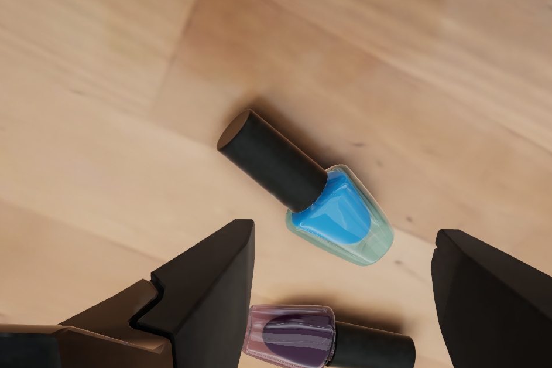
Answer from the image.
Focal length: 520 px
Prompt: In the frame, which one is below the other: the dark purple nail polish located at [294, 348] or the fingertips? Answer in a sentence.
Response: The dark purple nail polish located at [294, 348] appears below the fingertips in the frame.

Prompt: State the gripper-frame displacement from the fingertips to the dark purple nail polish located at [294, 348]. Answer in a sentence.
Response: The dark purple nail polish located at [294, 348] is 0.011 metres to the left, 0.066 metres down and 0.048 metres forward.

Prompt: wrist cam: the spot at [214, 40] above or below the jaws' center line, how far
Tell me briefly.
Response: Offset is 0.037 metres up.

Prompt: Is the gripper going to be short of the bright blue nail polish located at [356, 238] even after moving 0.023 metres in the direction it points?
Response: Yes.

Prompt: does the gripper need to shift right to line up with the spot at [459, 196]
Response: Yes.

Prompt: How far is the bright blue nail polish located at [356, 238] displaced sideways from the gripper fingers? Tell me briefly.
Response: Around 0.008 metres to the right.

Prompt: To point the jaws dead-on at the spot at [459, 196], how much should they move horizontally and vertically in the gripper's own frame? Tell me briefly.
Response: You'd move 0.044 metres to the right and 0.015 metres down.

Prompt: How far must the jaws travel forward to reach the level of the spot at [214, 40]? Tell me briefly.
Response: Roughly 0.051 metres ahead of the tips.

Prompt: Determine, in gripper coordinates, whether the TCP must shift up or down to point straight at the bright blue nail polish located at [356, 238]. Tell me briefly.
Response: Move down.

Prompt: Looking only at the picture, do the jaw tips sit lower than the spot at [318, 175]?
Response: Yes.

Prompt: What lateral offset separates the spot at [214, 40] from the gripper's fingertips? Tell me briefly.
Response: For the spot at [214, 40]: 0.034 metres to the left.

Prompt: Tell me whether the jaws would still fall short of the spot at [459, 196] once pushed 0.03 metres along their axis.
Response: Yes.

